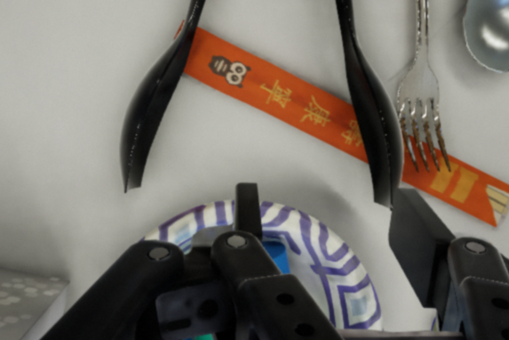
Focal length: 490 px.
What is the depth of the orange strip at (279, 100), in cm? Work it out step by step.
True size ≈ 2.6 cm
Opposite edges: (272, 115), (292, 74)
Size in pixels = √((292 − 272)² + (115 − 74)²) = 46 px
Distance from the camera = focal length × true size ÷ size in pixels = 490 × 2.6 ÷ 46 = 27.7 cm
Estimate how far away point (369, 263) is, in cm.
29.7
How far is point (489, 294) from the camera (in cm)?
9.7
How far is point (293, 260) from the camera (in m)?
0.289
